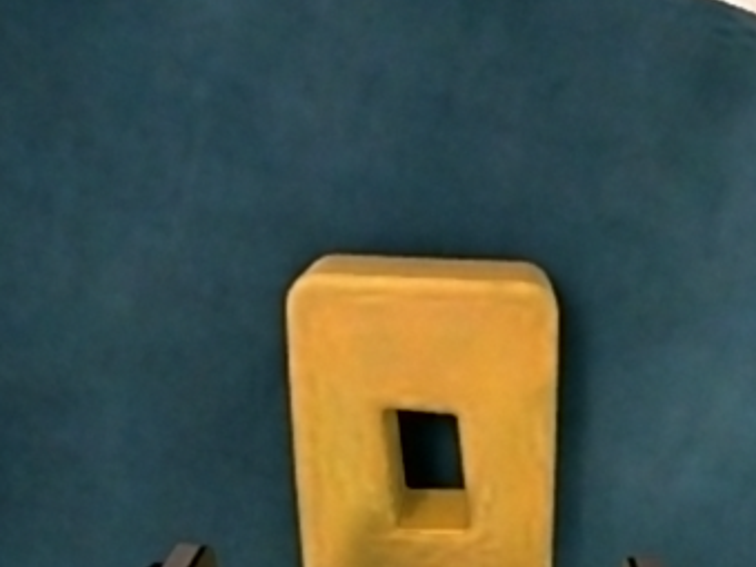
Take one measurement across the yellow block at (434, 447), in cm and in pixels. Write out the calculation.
Real size ≈ 7.1 cm
Edge pixels: (293, 444), (555, 450)
Size in pixels = sqrt((555 - 293)^2 + (450 - 444)^2) = 262 px
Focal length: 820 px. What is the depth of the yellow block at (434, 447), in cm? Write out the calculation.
Depth = focal length * real size / size in pixels = 820 * 7.1 / 262 = 22.2 cm
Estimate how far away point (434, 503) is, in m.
0.233
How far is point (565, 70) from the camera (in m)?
0.233
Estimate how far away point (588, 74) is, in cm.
23.4
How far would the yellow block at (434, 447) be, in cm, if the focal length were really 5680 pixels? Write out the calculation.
Depth = focal length * real size / size in pixels = 5680 * 7.1 / 262 = 153.9 cm
